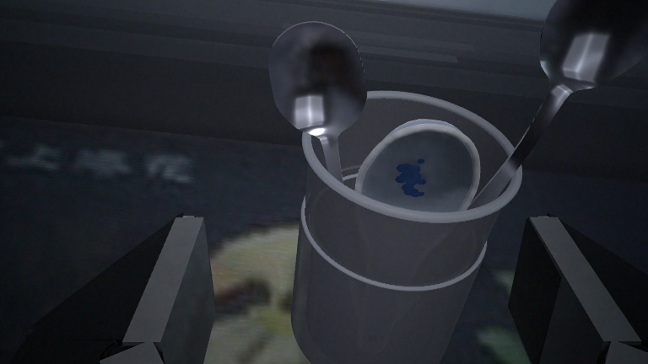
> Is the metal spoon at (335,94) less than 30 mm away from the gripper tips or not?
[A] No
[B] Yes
A
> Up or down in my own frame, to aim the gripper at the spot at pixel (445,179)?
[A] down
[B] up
A
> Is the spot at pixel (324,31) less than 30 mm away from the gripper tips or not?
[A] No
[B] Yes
A
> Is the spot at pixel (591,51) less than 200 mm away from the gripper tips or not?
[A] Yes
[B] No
A
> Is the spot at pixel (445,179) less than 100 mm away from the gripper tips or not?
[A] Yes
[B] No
A
